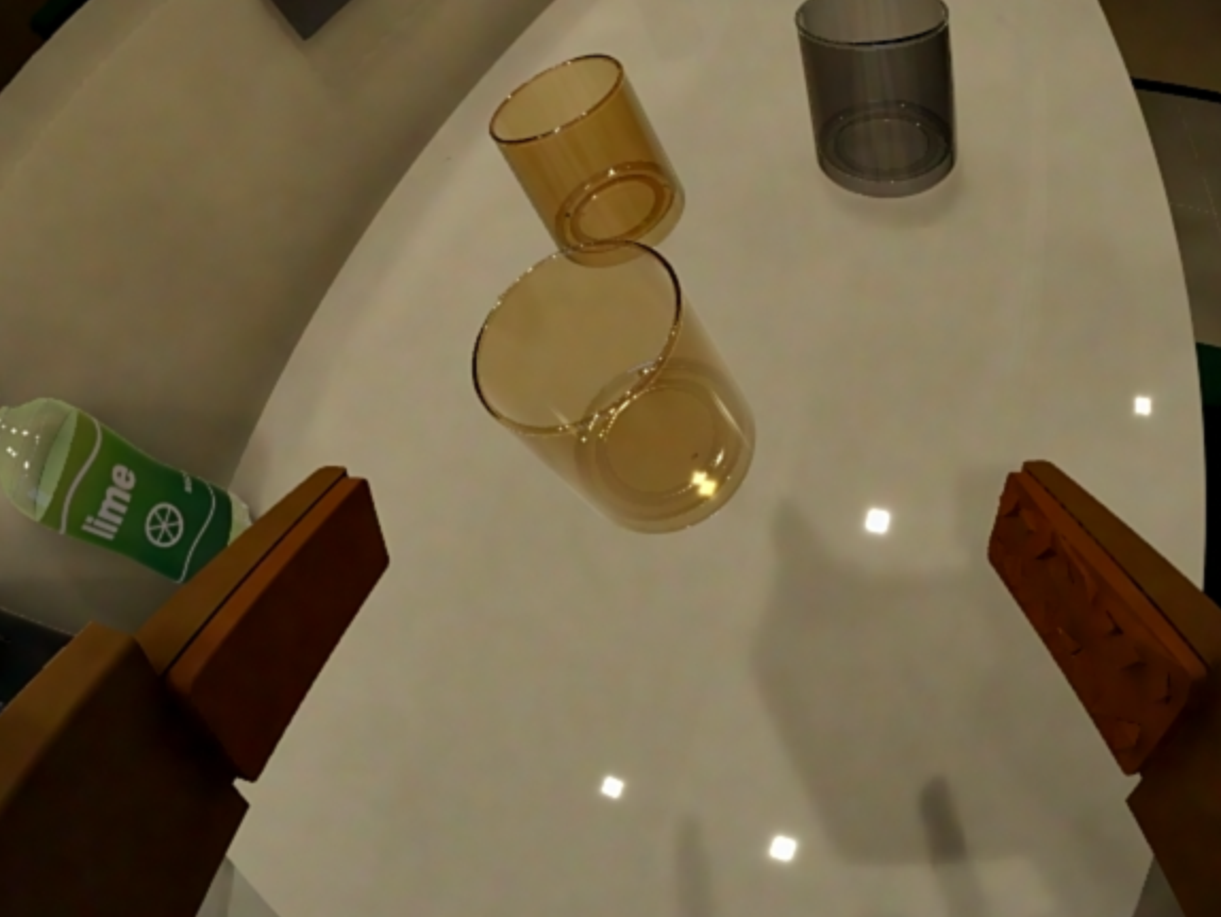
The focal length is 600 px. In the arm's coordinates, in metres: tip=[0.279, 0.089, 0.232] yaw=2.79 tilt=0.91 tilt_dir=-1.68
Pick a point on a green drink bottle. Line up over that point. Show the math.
Green drink bottle: pixel (94, 503)
Going straight down, the gripper lands at: (819, 651)
Gap right in the image ≈ -0.345 m
Gap up in the image ≈ 0.040 m
Image right, in the arm's axes = (cos(yaw), sin(yaw)) = (cos(2.79), sin(2.79)) = (-0.939, 0.344)
Image up, in the arm's axes = (-sin(yaw), cos(yaw)) = (-0.344, -0.939)
Move = gap right * image right + gap up * image up = -0.345 * (-0.939, 0.344) + 0.040 * (-0.344, -0.939) = (0.310, -0.156) m
New position = tip + move = (0.279, 0.089) + (0.310, -0.156) = (0.589, -0.067) m
Distance to move = sqrt(0.310^2 + (-0.156)^2) = 0.347 m
Lined up before moving (within 0.02 m)? 0.347 >= 0.02, so no
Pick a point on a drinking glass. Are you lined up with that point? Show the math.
Drinking glass: pixel (603, 426)
Going straight down, the gripper lands at: (819, 651)
Gap right in the image ≈ -0.044 m
Gap up in the image ≈ 0.053 m
Image right, in the arm's axes = (cos(yaw), sin(yaw)) = (cos(2.79), sin(2.79)) = (-0.939, 0.344)
Image up, in the arm's axes = (-sin(yaw), cos(yaw)) = (-0.344, -0.939)
Move = gap right * image right + gap up * image up = -0.044 * (-0.939, 0.344) + 0.053 * (-0.344, -0.939) = (0.023, -0.065) m
New position = tip + move = (0.279, 0.089) + (0.023, -0.065) = (0.302, 0.024) m
Distance to move = sqrt(0.023^2 + (-0.065)^2) = 0.069 m
Lined up (within 0.02 m)? 0.069 >= 0.02, so no
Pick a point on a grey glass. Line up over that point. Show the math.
Grey glass: pixel (892, 147)
Going straight down, the gripper lands at: (819, 651)
Gap right in the image ≈ 0.062 m
Gap up in the image ≈ 0.204 m
Image right, in the arm's axes = (cos(yaw), sin(yaw)) = (cos(2.79), sin(2.79)) = (-0.939, 0.344)
Image up, in the arm's axes = (-sin(yaw), cos(yaw)) = (-0.344, -0.939)
Move = gap right * image right + gap up * image up = 0.062 * (-0.939, 0.344) + 0.204 * (-0.344, -0.939) = (-0.128, -0.170) m
New position = tip + move = (0.279, 0.089) + (-0.128, -0.170) = (0.151, -0.081) m
Distance to move = sqrt((-0.128)^2 + (-0.170)^2) = 0.213 m
Lined up before moving (within 0.02 m)? 0.213 >= 0.02, so no
